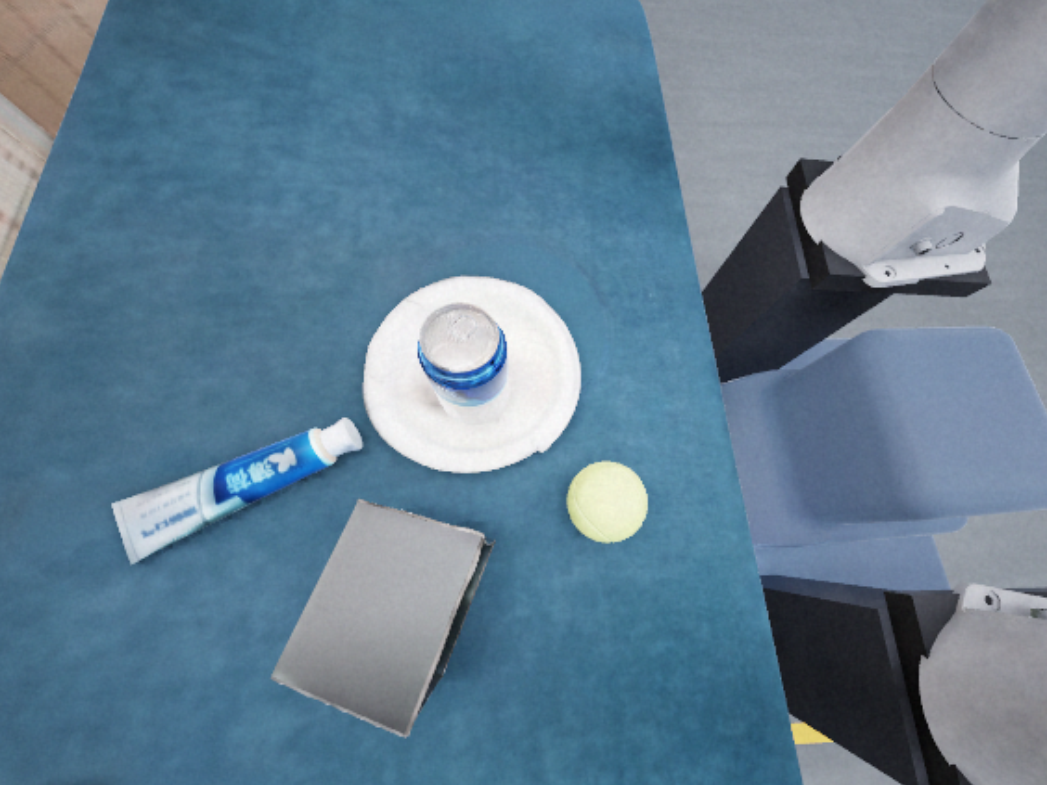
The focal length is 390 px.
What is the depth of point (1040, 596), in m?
0.346
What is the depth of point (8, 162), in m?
0.391
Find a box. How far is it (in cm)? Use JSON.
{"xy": [349, 661], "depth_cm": 22.2}
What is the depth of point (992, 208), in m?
0.381
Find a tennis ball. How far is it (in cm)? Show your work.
Position in the image: (622, 509)
Endpoints: (568, 501), (647, 501)
Size in pixels = 647 - 568 = 79 px
True size ≈ 6.3 cm
Depth = focal length × true size / size in pixels = 390 × 6.3 / 79 = 31.1 cm
